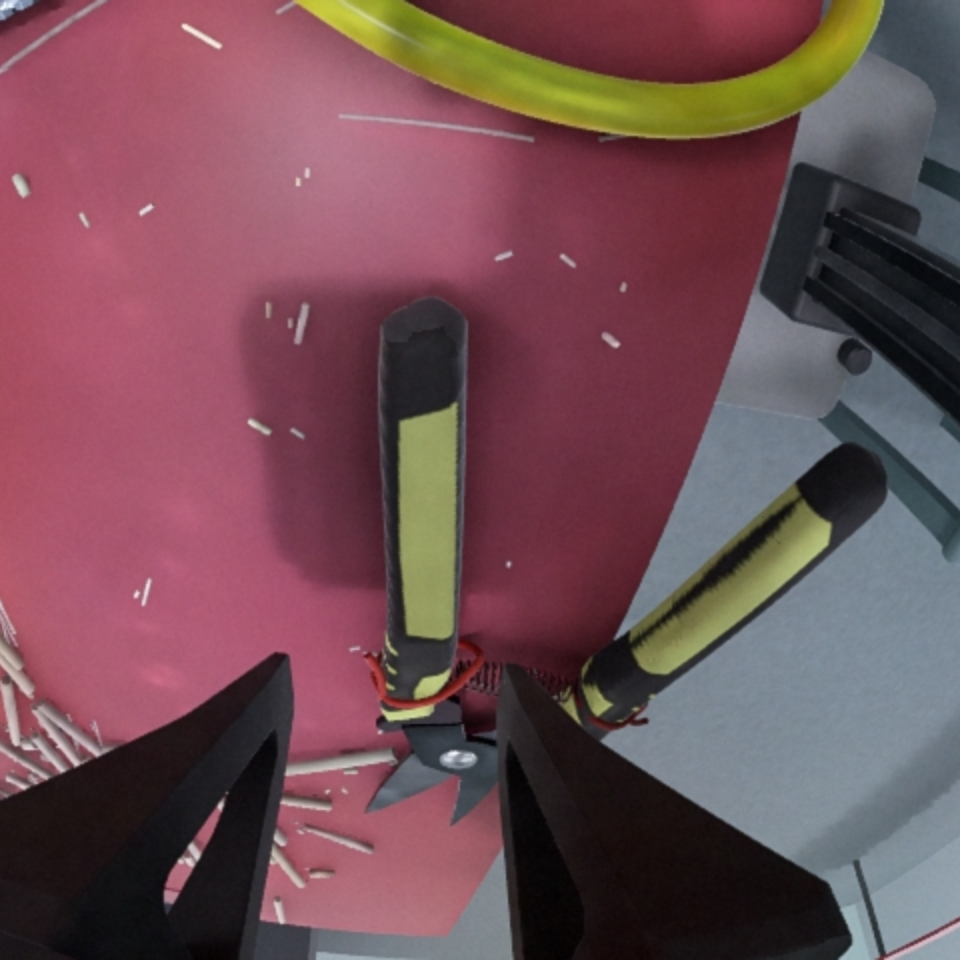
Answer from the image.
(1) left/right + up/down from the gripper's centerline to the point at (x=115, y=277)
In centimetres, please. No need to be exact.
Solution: You'd go 5 centimetres left and 8 centimetres up.
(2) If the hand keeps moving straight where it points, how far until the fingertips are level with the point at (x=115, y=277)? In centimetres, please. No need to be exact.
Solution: I'd say 2 centimetres.
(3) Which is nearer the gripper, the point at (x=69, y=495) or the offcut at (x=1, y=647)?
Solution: The point at (x=69, y=495) is nearer.
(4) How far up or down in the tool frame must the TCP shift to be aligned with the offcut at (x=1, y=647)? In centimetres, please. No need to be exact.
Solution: It's 4 centimetres down in the gripper's frame.
